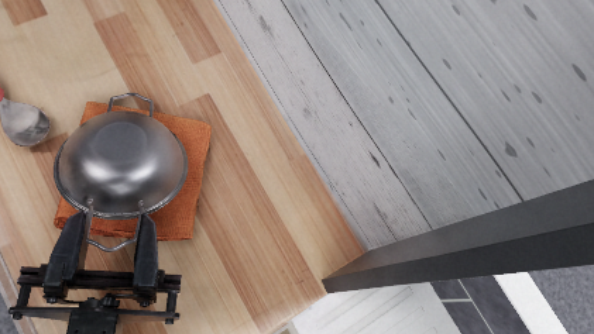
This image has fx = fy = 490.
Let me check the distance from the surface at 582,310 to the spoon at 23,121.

118.8 centimeters.

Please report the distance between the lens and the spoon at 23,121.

39.1 centimeters.

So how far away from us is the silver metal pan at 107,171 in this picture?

33.6 centimeters.

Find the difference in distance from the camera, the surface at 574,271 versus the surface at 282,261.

73.9 centimeters.

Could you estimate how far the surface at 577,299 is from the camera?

112.8 centimeters.

